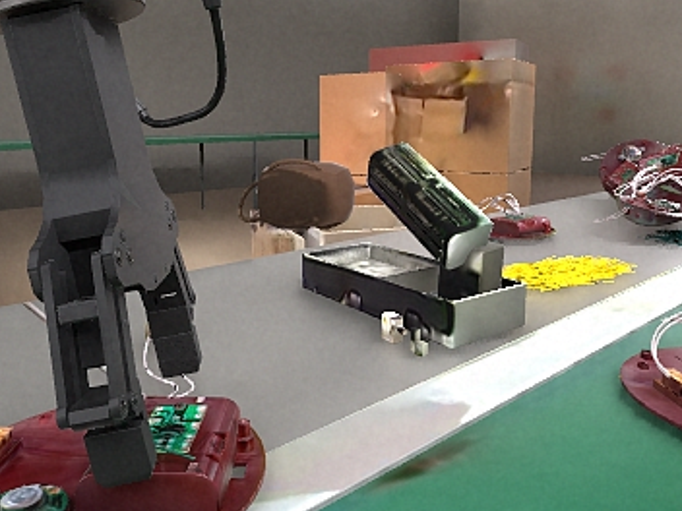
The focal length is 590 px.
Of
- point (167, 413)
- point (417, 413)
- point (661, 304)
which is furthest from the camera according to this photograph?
point (661, 304)

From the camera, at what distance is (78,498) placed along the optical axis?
203 mm

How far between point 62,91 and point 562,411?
0.860 ft

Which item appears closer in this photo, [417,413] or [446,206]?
[417,413]

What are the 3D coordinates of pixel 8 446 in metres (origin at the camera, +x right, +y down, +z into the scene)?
(-0.133, 0.076, 0.238)

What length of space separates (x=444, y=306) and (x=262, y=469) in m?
0.170

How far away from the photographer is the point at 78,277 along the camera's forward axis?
19.2cm

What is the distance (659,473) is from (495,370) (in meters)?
0.098

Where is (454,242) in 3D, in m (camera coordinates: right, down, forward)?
(0.071, -0.009, 0.378)

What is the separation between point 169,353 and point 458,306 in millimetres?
180

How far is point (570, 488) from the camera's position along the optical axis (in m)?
0.241

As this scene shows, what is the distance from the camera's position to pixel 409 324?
1.295 ft

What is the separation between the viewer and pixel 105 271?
0.566 ft

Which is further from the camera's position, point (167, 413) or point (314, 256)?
point (314, 256)

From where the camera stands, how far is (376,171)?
0.425 meters

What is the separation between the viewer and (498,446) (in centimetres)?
27.0

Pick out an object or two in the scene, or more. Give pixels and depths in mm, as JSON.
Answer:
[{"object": "open rectangular box", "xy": [386, 281], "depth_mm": 407}]

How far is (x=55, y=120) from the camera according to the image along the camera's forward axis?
18.1 centimetres
